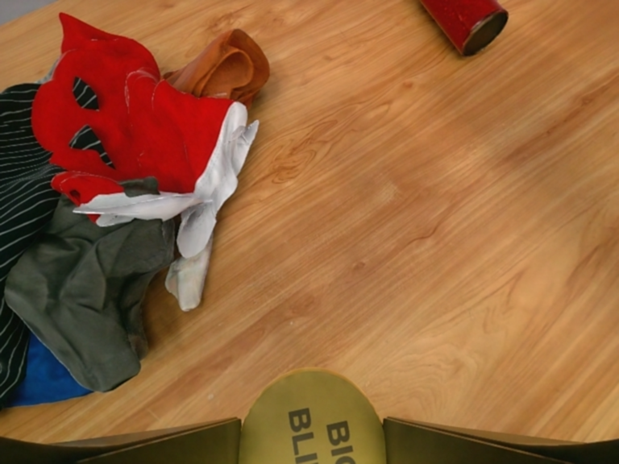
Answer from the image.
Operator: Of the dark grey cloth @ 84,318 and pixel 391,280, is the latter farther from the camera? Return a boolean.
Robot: True
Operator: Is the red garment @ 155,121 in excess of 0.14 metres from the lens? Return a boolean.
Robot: True
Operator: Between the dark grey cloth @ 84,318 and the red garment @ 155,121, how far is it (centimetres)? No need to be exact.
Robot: 14 centimetres.
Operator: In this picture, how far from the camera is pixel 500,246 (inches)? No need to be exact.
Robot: 8 inches.
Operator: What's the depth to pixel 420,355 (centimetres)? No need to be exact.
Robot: 17 centimetres.
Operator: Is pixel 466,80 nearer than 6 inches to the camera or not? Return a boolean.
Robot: False
